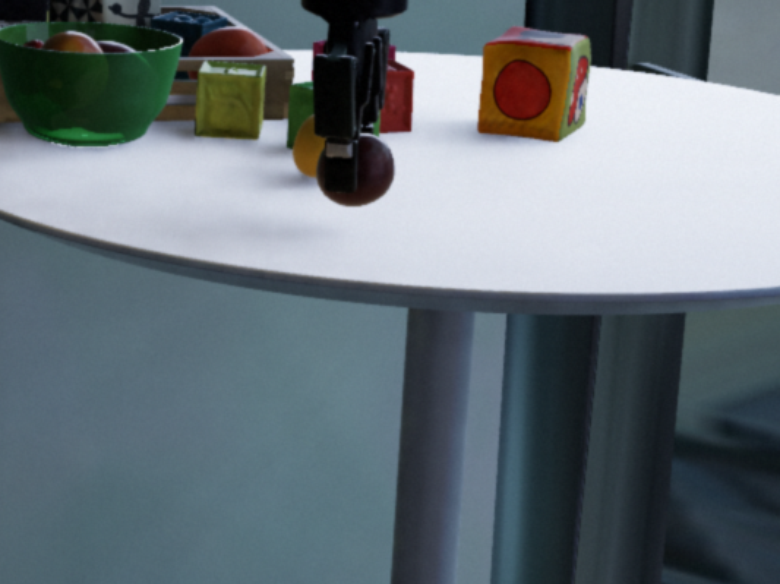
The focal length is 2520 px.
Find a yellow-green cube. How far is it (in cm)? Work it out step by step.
Pixel: (218, 95)
Edge pixels: (196, 98), (263, 102)
Apparent size = √((263 − 196)² + (102 − 98)²) = 67 px
Actual size ≈ 5.6 cm
Distance from the camera = focal length × actual size ÷ apparent size = 2520 × 5.6 ÷ 67 = 210.6 cm
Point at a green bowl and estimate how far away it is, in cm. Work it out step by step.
Pixel: (73, 90)
Edge pixels: (3, 84), (170, 84)
Apparent size = 170 − 3 = 167 px
Actual size ≈ 13.4 cm
Distance from the camera = focal length × actual size ÷ apparent size = 2520 × 13.4 ÷ 167 = 202.2 cm
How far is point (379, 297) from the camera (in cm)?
170.5
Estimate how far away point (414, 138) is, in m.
2.15
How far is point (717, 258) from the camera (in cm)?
179.2
